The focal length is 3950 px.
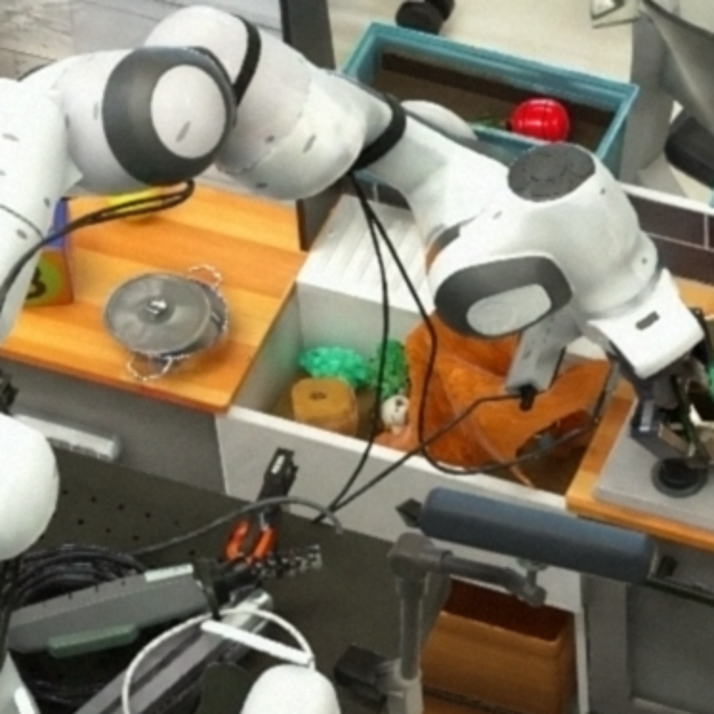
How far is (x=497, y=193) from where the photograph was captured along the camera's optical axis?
10.435 ft

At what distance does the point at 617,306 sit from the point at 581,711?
628mm

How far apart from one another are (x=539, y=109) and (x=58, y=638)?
0.718 metres

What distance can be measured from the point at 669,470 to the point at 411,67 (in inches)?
18.21

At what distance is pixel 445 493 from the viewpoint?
2.906 meters

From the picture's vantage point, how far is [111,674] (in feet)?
10.459

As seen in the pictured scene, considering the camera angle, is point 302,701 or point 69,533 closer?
point 302,701

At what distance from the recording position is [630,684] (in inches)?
144.49

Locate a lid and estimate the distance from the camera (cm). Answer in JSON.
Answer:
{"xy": [130, 312], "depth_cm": 359.5}

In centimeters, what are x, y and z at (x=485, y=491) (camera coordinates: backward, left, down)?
(-350.4, -11.4, 11.9)

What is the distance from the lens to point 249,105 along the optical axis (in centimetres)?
302.2

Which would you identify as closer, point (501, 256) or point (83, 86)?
point (83, 86)

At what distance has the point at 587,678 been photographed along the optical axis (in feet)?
12.065

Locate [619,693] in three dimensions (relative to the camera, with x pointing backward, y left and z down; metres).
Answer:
(-3.670, -0.244, 0.313)

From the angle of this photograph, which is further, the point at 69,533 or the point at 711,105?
the point at 711,105

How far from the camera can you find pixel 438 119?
3.484 metres

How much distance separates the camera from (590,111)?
11.709 feet

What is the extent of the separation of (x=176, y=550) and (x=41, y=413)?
1.580 feet
